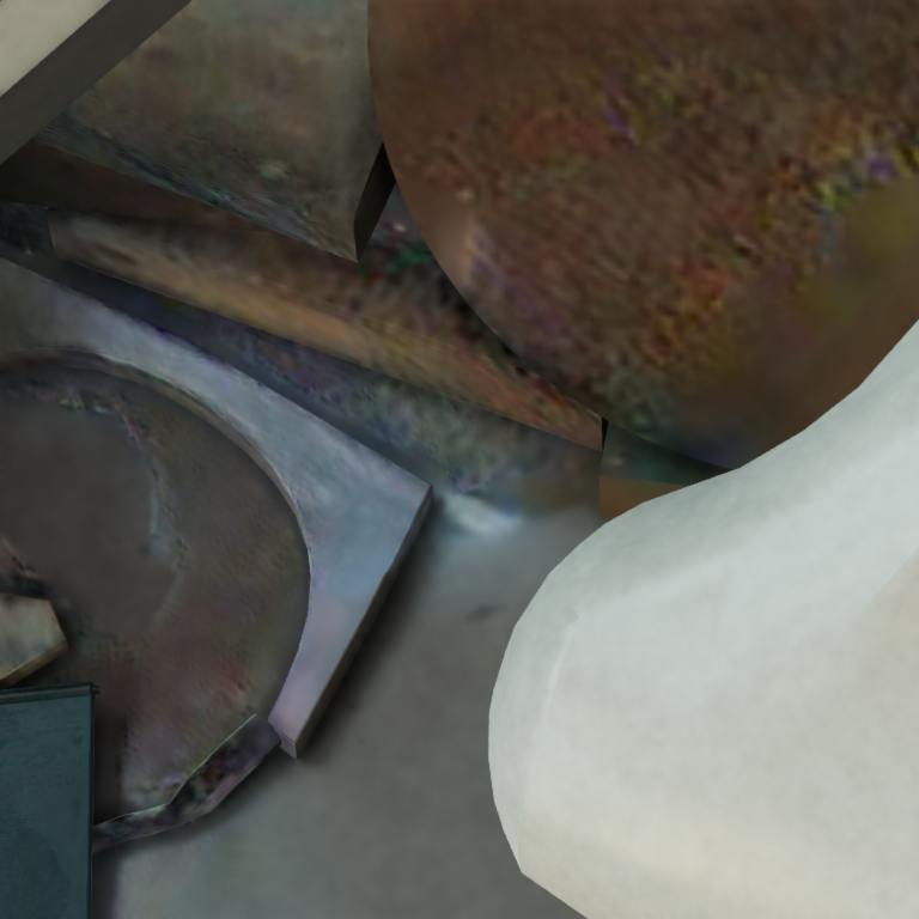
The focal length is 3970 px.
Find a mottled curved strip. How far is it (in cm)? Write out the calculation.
Location: (253, 738)
Edges: (114, 845), (276, 732)
Apparent size = sqrt((276 - 114)^2 + (845 - 732)^2) = 198 px
True size ≈ 6.3 cm
Depth = focal length * true size / apparent size = 3970 * 6.3 / 198 = 126.3 cm
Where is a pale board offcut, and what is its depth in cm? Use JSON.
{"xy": [365, 501], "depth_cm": 131.5}
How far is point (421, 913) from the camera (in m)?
1.25
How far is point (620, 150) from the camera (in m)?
1.24
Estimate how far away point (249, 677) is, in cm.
129.6
